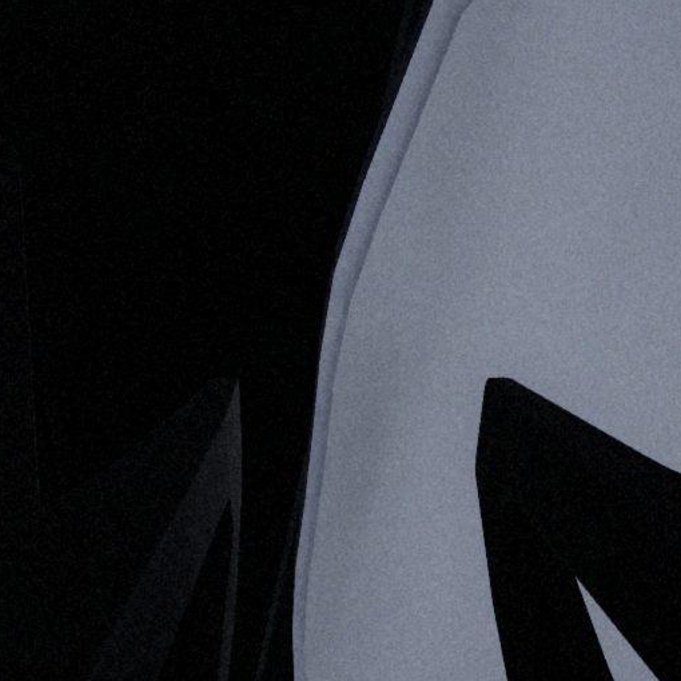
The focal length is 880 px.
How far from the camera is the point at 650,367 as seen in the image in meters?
0.137

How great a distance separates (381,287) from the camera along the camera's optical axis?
0.419 ft

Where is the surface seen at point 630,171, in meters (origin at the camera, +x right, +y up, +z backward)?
(0.039, 0.023, -0.121)

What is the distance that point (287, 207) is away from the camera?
1.028 meters

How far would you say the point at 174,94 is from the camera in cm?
95.6

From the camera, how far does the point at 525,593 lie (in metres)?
0.091

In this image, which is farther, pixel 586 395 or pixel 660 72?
pixel 586 395

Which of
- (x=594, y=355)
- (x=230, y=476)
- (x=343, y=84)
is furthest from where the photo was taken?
(x=343, y=84)

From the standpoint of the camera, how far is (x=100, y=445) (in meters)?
1.184

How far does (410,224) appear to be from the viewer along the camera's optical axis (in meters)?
0.123

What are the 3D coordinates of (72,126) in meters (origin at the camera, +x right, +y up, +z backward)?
(-0.283, 0.227, -0.913)

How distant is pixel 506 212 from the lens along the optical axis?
0.123m

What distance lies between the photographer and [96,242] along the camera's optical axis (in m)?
1.038

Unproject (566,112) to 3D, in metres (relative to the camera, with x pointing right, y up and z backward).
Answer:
(0.030, 0.030, -0.116)

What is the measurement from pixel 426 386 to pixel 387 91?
653mm

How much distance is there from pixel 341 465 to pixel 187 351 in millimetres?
994

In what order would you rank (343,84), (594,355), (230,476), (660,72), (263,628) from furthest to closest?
(263,628) → (343,84) → (594,355) → (660,72) → (230,476)

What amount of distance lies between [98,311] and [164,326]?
0.277ft

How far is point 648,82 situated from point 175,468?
82 millimetres

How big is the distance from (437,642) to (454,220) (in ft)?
0.274

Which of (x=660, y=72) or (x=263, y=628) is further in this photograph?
(x=263, y=628)

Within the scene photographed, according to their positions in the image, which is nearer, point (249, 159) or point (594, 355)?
point (594, 355)

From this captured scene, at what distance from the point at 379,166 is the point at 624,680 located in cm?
11.3
